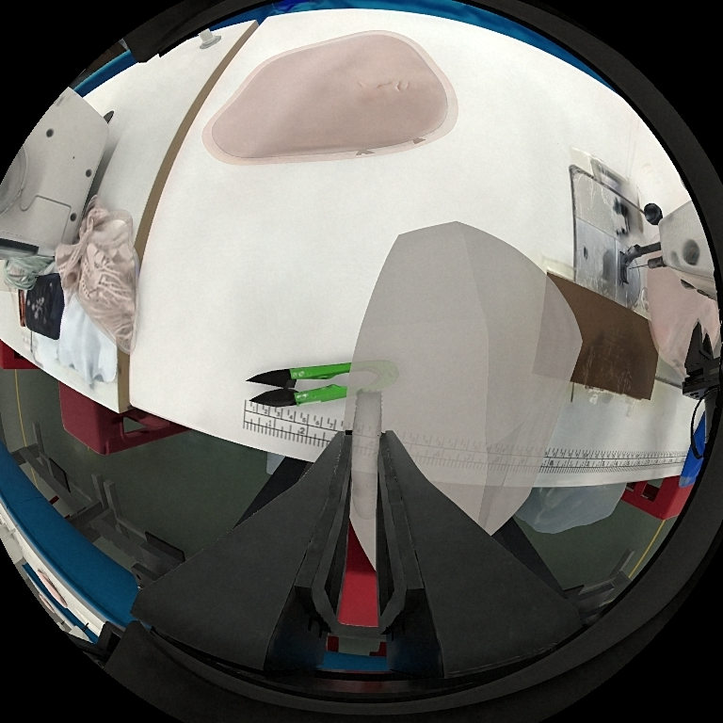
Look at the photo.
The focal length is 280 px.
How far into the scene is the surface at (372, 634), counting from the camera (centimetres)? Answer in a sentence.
The z-distance from the camera to the surface at (372, 634) is 80 centimetres.
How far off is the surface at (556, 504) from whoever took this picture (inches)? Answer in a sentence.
The surface at (556, 504) appears at a camera distance of 19 inches.
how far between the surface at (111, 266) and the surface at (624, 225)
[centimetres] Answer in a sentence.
The estimated distance from the surface at (624, 225) to the surface at (111, 266) is 50 centimetres.
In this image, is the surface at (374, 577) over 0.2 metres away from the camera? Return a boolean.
True
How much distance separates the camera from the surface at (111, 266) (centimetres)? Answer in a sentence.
The camera is separated from the surface at (111, 266) by 17 centimetres.
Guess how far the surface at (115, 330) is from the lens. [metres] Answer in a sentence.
The estimated depth of the surface at (115, 330) from the camera is 0.19 metres.
